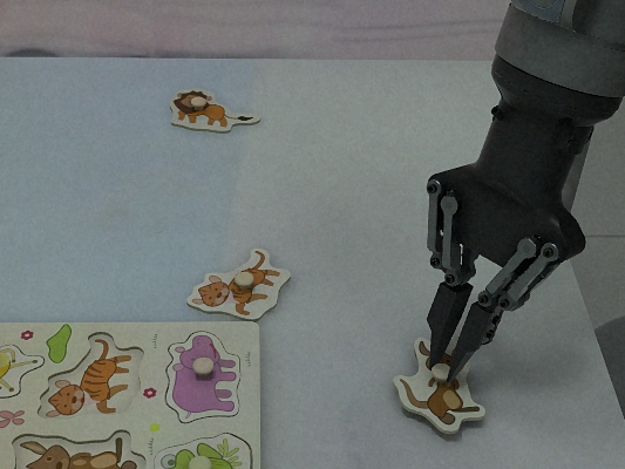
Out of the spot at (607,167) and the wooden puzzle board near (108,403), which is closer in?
Going with the wooden puzzle board near (108,403).
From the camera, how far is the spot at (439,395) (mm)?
I'd say 591 mm.
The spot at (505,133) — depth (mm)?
It's about 515 mm away.
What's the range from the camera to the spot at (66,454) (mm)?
Looks like 556 mm.
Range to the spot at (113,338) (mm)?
Around 620 mm.
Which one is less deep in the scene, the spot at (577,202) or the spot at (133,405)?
The spot at (133,405) is in front.
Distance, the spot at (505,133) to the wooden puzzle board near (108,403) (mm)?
Around 281 mm.
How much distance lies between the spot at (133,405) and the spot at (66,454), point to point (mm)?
Best guess: 48 mm.
